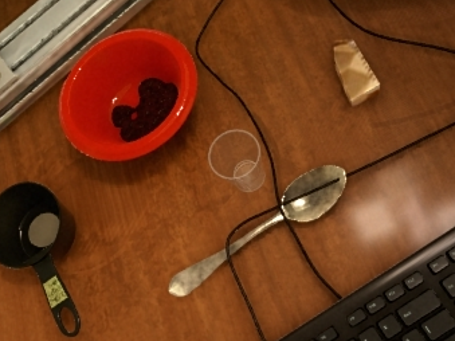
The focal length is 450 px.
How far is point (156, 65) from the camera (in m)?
0.486
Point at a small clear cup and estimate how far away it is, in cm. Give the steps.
Location: (244, 152)
Endpoints: (229, 130), (241, 190)
Size in pixels = sqrt((241 - 229)**2 + (190 - 130)**2) = 61 px
True size ~ 5.9 cm
Distance = focal length * true size / size in pixels = 450 * 5.9 / 61 = 43.5 cm
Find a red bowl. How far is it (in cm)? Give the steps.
Location: (124, 61)
Endpoints: (75, 147), (180, 43)
Size in pixels = sqrt((180 - 75)**2 + (147 - 43)**2) = 148 px
True size ~ 14.8 cm
Distance = focal length * true size / size in pixels = 450 * 14.8 / 148 = 45.0 cm
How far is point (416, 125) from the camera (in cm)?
43.4
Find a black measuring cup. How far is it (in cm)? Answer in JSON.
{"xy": [2, 227], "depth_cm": 45.9}
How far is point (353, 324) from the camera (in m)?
0.370
